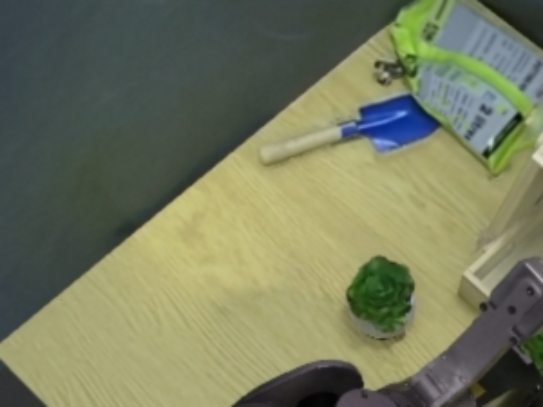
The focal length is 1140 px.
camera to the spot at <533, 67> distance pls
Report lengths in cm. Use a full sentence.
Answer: From the lens, the spot at <533, 67> is about 120.2 centimetres away.
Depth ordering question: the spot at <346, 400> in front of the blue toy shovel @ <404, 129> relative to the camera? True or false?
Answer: true
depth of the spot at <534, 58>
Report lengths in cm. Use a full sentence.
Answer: The image puts the spot at <534, 58> at a depth of 121.6 centimetres.
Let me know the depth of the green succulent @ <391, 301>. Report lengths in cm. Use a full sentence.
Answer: In camera coordinates, the green succulent @ <391, 301> has a depth of 104.5 centimetres.
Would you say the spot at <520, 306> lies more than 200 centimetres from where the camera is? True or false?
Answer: false
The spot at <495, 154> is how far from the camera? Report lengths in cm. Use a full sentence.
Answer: Along the camera's viewing axis, the spot at <495, 154> is 115.3 centimetres out.
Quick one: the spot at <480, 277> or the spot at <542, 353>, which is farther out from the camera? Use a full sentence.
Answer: Looking at the spot at <542, 353> and the spot at <480, 277>, the one further back is the spot at <480, 277>.
